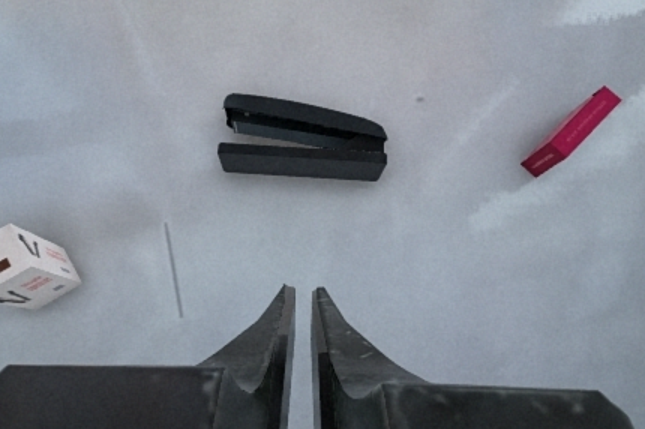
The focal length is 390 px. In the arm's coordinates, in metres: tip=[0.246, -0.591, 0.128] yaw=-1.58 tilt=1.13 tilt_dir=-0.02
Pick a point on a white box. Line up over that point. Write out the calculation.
White box: pixel (6, 267)
Going straight down, the gripper lands at: (293, 315)
Gap right in the image ≈ -0.169 m
Gap up in the image ≈ 0.017 m
Image right, in the arm's axes = (cos(yaw), sin(yaw)) = (cos(-1.58), sin(-1.58)) = (-0.009, -1.000)
Image up, in the arm's axes = (-sin(yaw), cos(yaw)) = (1.000, -0.009)
Move = gap right × image right + gap up × image up = -0.169 × (-0.009, -1.000) + 0.017 × (1.000, -0.009) = (0.019, 0.169) m
Target = tip + move = (0.246, -0.591) + (0.019, 0.169) = (0.265, -0.422) m
Distance to move = √(0.019² + 0.169²) = 0.170 m
Lined up to begin with (within 0.02 m)? 0.170 ≥ 0.02, so no
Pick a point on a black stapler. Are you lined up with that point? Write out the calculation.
Black stapler: pixel (341, 153)
Going straight down, the gripper lands at: (293, 315)
Gap right in the image ≈ 0.029 m
Gap up in the image ≈ 0.111 m
Image right, in the arm's axes = (cos(yaw), sin(yaw)) = (cos(-1.58), sin(-1.58)) = (-0.009, -1.000)
Image up, in the arm's axes = (-sin(yaw), cos(yaw)) = (1.000, -0.009)
Move = gap right × image right + gap up × image up = 0.029 × (-0.009, -1.000) + 0.111 × (1.000, -0.009) = (0.111, -0.030) m
Target = tip + move = (0.246, -0.591) + (0.111, -0.030) = (0.357, -0.621) m
Distance to move = √(0.111² + (-0.030)²) = 0.115 m
Lined up (within 0.02 m)? 0.115 ≥ 0.02, so no
